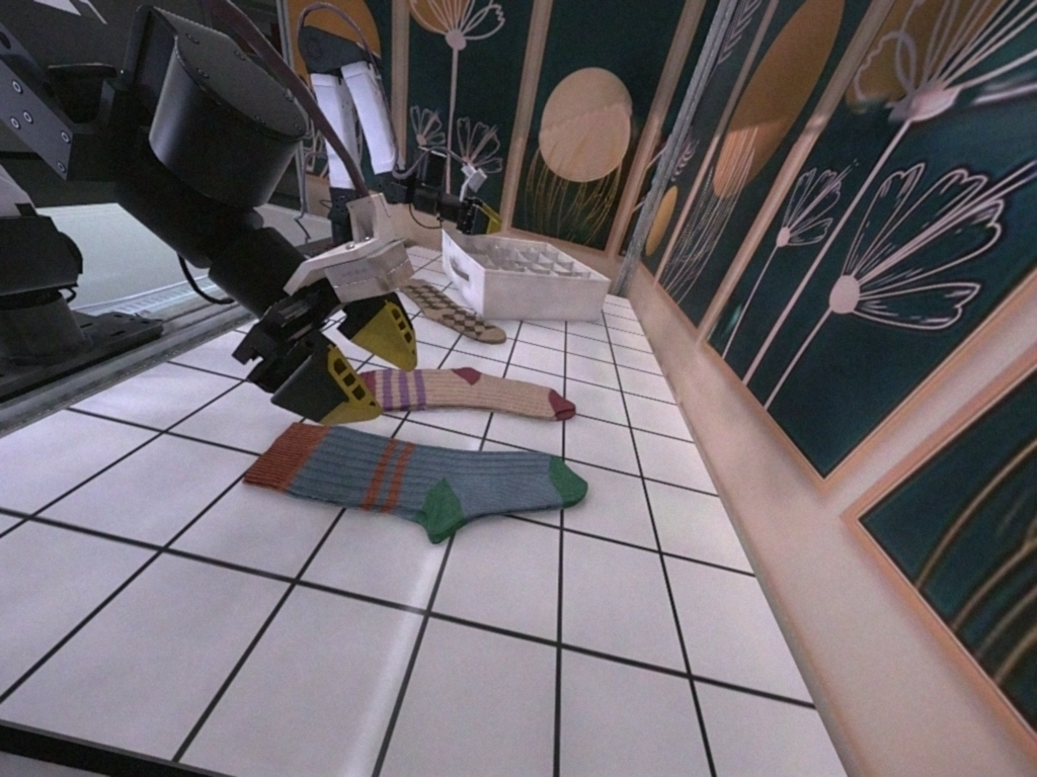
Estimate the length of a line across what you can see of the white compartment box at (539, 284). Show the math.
Physical span ≈ 41.0 cm
Edge pixels: (444, 272), (607, 293)
Apparent span = √((607 − 444)² + (293 − 272)²) = 164 px
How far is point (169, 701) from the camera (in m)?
0.193
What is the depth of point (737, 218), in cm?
55.8
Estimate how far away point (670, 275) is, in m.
0.787
